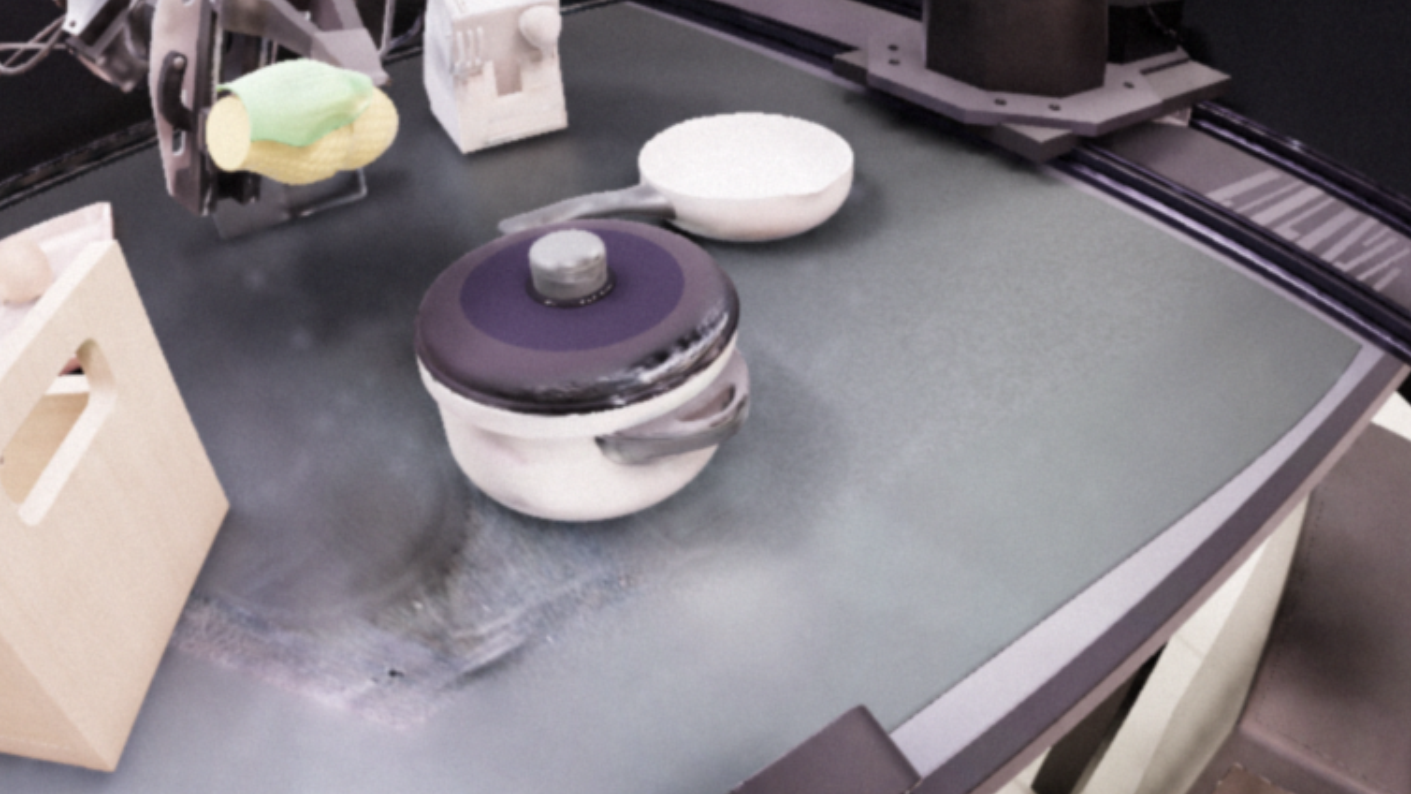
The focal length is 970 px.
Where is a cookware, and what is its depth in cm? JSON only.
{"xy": [573, 296], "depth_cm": 33.3}
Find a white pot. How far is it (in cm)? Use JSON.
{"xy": [663, 454], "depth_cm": 31.6}
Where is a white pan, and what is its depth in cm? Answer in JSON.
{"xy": [693, 171], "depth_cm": 55.7}
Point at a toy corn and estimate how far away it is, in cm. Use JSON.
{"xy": [326, 100], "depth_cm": 28.9}
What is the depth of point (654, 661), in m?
0.305
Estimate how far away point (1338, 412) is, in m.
0.356
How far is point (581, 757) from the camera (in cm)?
28.1
